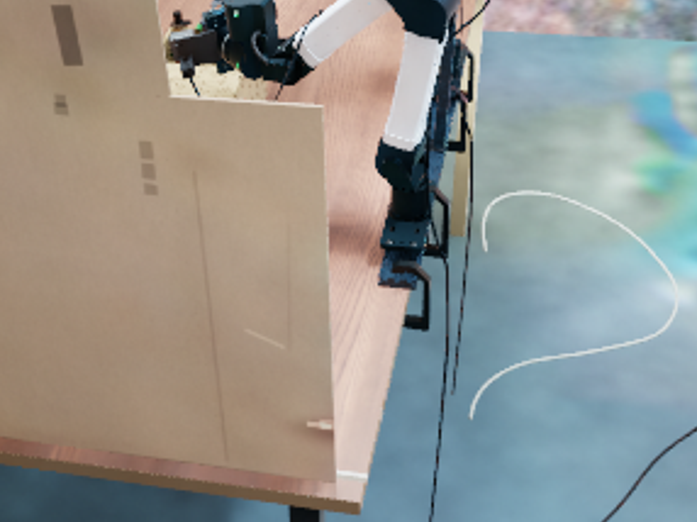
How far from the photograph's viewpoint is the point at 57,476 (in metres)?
2.597

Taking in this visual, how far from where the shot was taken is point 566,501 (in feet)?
8.404

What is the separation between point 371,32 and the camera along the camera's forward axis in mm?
2658

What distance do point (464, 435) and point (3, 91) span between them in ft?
5.392

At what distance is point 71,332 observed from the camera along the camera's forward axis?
1514 millimetres

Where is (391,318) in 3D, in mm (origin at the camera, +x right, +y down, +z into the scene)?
(65, 89, 1877)

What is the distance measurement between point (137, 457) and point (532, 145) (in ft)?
7.626

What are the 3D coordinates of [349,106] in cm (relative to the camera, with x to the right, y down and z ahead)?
(0.0, -30.0, 240.6)

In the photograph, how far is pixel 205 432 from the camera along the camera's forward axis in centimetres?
158.0

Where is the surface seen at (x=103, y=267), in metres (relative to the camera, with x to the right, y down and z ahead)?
(-0.295, 0.007, 1.440)

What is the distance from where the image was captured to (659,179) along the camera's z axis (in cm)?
355.9

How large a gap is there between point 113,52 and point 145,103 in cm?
6.4

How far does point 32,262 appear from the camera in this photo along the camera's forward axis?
1454 mm

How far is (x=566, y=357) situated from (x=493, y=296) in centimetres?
28.3

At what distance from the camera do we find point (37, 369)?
1.564 metres

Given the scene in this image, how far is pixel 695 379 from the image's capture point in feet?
9.431
